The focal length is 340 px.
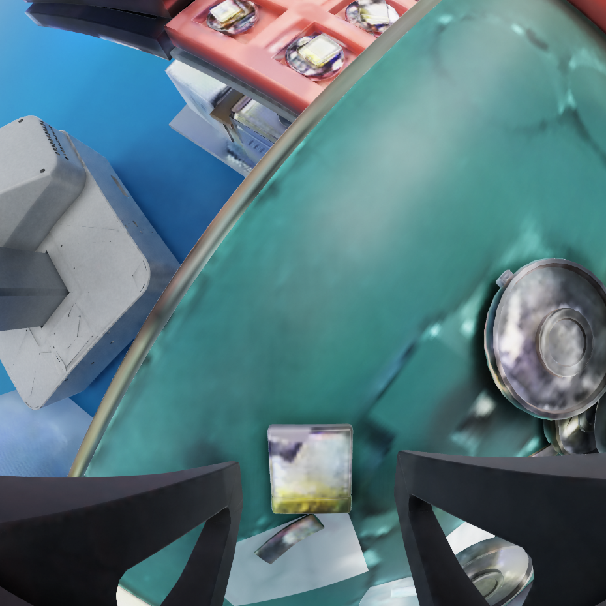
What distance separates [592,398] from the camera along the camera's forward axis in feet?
0.228

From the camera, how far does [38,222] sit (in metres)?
0.548

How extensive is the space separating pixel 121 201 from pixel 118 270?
18.8 centimetres

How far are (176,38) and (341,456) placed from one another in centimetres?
32.6

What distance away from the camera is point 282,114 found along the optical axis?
24.5cm

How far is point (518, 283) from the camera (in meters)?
0.082

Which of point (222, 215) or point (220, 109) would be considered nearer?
point (222, 215)

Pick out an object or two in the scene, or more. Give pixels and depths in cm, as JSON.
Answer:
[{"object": "small square block", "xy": [306, 484], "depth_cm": 8.8}, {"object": "round grey disc", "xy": [560, 318], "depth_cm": 7.5}]

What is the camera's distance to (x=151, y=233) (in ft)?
2.398

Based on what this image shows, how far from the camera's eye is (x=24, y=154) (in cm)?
46.4

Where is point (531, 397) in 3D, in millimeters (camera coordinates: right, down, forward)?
(62, 25, 76)

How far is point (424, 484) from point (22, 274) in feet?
2.294

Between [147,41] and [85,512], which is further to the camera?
[147,41]

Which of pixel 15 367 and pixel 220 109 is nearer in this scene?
pixel 220 109

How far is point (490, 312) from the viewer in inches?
3.26

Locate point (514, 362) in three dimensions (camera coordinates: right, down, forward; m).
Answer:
(0.057, 0.016, 0.079)

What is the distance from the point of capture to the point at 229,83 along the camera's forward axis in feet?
0.798

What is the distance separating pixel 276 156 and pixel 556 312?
90 millimetres
